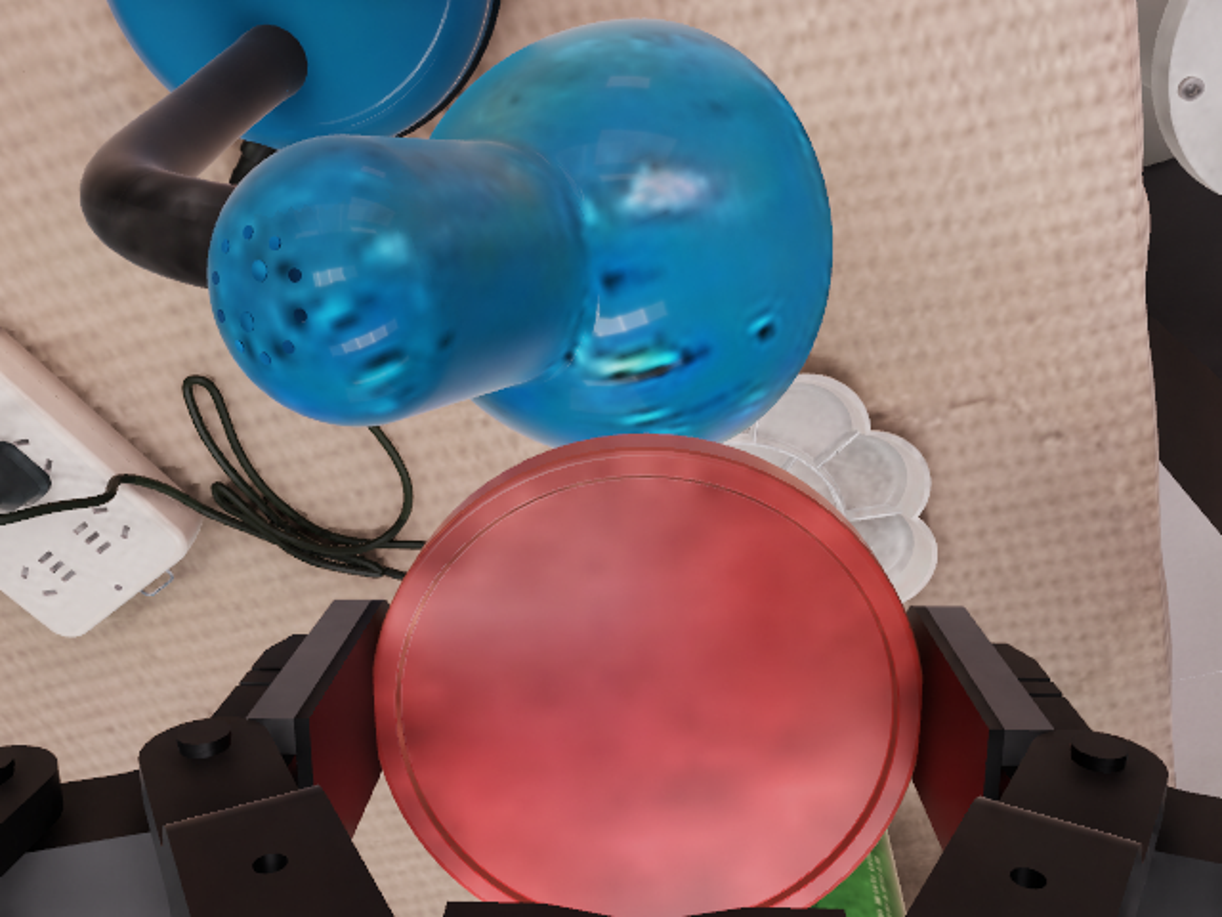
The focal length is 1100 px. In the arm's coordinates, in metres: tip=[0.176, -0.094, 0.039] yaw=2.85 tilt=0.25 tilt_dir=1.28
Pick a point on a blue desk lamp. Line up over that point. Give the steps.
Blue desk lamp: pixel (650, 197)
Where the gripper would land: (647, 358)
Error right in the image ≈ 0.000 m
Error up in the image ≈ 0.034 m
Image right, in the arm's axes = (cos(yaw), sin(yaw)) = (cos(2.85), sin(2.85)) = (-0.958, 0.287)
Image up, in the arm's axes = (-sin(yaw), cos(yaw)) = (-0.287, -0.958)
Move = error right * image right + error up * image up = 0.000 * (-0.958, 0.287) + 0.034 * (-0.287, -0.958) = (-0.010, -0.033) m
New position = tip + move = (0.176, -0.094) + (-0.010, -0.033) = (0.166, -0.127) m
Distance to move = sqrt((-0.010)^2 + (-0.033)^2) = 0.034 m
Already lined up (within 0.02 m)? 0.034 >= 0.02, so no
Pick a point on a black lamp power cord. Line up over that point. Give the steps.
Black lamp power cord: pixel (251, 524)
Where the gripper would land: (647, 358)
Error right in the image ≈ -0.181 m
Error up in the image ≈ -0.168 m
Image right, in the arm's axes = (cos(yaw), sin(yaw)) = (cos(2.85), sin(2.85)) = (-0.958, 0.287)
Image up, in the arm's axes = (-sin(yaw), cos(yaw)) = (-0.287, -0.958)
Move = error right * image right + error up * image up = -0.181 * (-0.958, 0.287) + (-0.168) * (-0.287, -0.958) = (0.222, 0.109) m
New position = tip + move = (0.176, -0.094) + (0.222, 0.109) = (0.398, 0.015) m
Distance to move = sqrt(0.222^2 + 0.109^2) = 0.247 m
Already lined up (within 0.02 m)? 0.247 >= 0.02, so no
